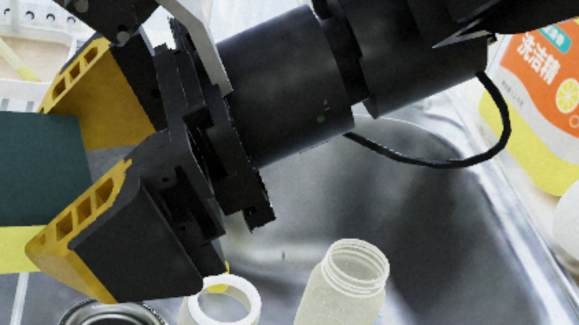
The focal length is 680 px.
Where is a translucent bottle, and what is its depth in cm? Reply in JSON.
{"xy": [349, 288], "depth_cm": 62.3}
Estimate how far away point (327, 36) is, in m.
0.275
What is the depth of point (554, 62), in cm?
59.4
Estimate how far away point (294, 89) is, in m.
0.267
